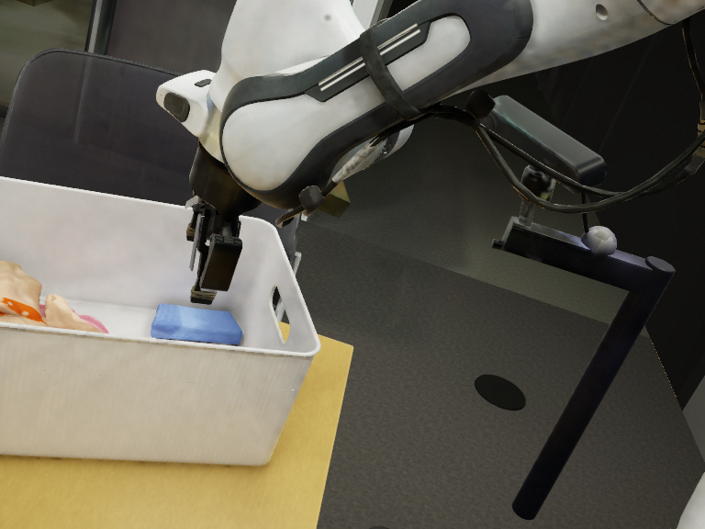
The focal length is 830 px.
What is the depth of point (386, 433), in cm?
269.5
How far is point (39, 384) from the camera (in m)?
0.756
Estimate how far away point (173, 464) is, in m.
0.853
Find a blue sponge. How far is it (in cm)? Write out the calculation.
Pixel: (169, 323)
Opposite edges: (153, 320), (239, 327)
Apparent span = sqrt((239 - 153)^2 + (327 - 320)^2) = 86 px
Actual span ≈ 11.0 cm
Depth = focal length * actual span / apparent span = 830 * 11.0 / 86 = 106.2 cm
